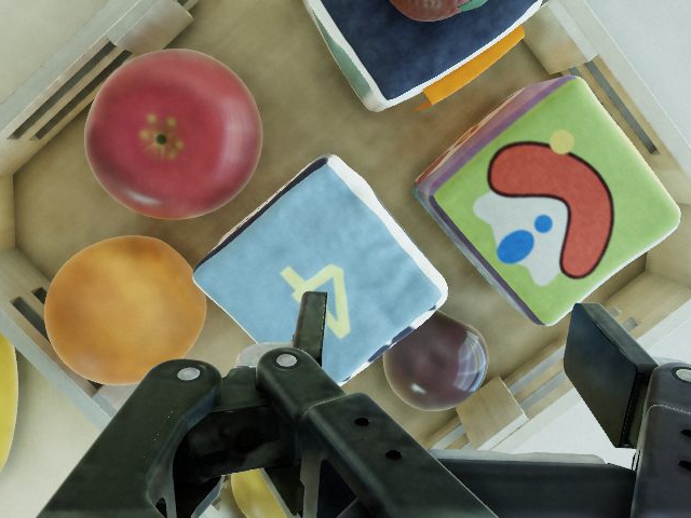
Q: If I'm looking through this camera, how far away is the red apple at (x=173, y=128)? (in mm)
A: 242
Q: how far away is the colourful cube at (x=513, y=188) from the camera in this shot
(in mm)
A: 236
Q: Does pixel (x=689, y=479) or the orange fruit at (x=114, y=316) sit farther from the camera?
A: orange fruit at (x=114, y=316)
Q: What depth would a depth sensor at the camera report for pixel (x=126, y=286)? (in mm)
A: 259
Q: Is pixel (x=358, y=219) farther from the camera than pixel (x=311, y=73), or is it the other way around?
A: pixel (x=311, y=73)
